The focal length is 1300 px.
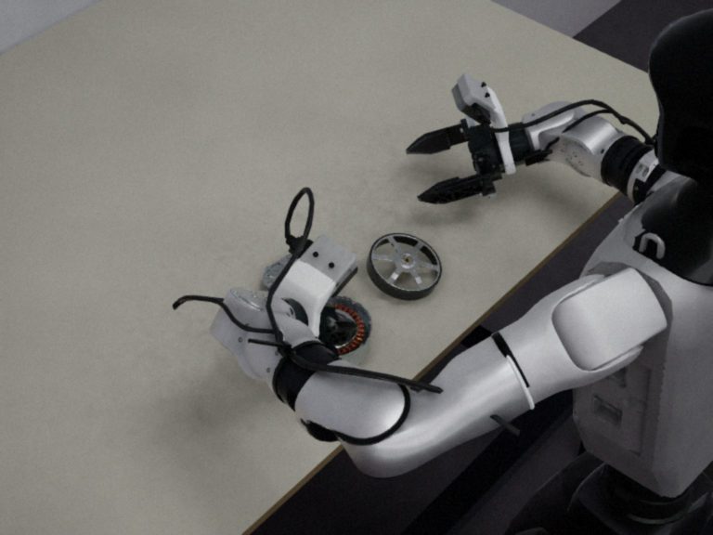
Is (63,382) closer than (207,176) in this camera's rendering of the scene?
Yes

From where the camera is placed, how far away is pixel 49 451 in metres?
1.309

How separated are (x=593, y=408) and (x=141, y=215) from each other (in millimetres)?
632

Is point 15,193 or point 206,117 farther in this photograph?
point 206,117

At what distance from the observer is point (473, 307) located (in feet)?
4.807

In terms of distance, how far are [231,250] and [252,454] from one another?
0.300 meters

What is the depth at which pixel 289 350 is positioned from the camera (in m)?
1.107

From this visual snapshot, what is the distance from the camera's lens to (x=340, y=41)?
6.013 ft

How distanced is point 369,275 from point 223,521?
350mm

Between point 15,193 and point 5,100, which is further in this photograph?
point 5,100

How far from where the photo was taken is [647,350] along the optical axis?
108.9 centimetres

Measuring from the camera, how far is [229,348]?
117.1 cm

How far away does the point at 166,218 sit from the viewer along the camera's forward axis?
1.561 m

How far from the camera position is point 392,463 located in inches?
40.94

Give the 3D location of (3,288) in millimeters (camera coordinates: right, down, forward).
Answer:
(-399, 24, 1471)

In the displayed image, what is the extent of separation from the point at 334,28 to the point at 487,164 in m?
0.445

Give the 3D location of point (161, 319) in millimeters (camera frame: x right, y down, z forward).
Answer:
(-216, 57, 1443)

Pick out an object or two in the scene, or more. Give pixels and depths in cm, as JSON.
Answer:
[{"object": "silver spoked rotor", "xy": [407, 261], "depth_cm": 147.9}]
